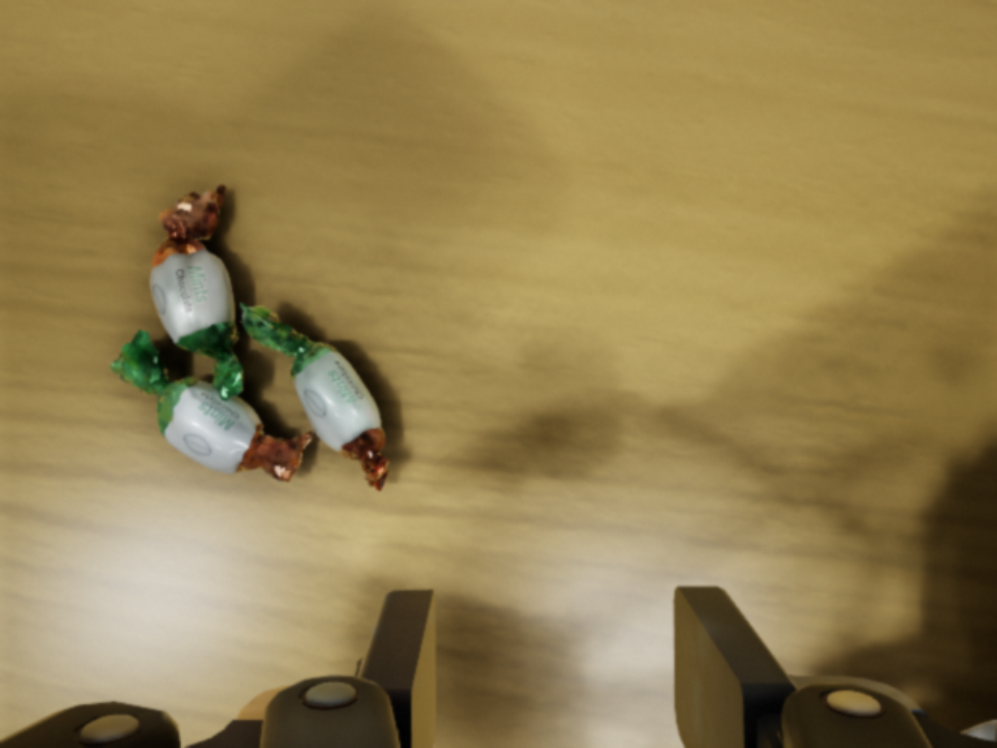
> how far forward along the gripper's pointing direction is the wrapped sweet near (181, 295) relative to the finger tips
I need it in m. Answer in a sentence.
Along the tool axis, the wrapped sweet near (181, 295) sits beyond the tool tip by 0.096 m.
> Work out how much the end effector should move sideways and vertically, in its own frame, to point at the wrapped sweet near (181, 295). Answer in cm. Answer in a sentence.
In the end effector's frame, pointing the fingers straight at the wrapped sweet near (181, 295) calls for a shift of 8.9 cm to the left and 5.5 cm up.
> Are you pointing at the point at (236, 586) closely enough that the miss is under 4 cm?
No
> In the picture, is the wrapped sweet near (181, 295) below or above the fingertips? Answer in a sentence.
In the picture, the wrapped sweet near (181, 295) is above the fingertips.
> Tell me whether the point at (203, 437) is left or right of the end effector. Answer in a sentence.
To center on the point at (203, 437), the arm must translate left.
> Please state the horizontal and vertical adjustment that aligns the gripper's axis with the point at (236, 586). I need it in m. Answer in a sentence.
The alignment correction needed for the point at (236, 586) in the gripper frame is 0.079 m to the left and 0.022 m down.
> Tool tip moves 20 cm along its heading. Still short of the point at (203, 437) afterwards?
No
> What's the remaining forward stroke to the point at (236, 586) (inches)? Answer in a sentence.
The approach-axis offset between the TCP and the point at (236, 586) is 4.1 in.
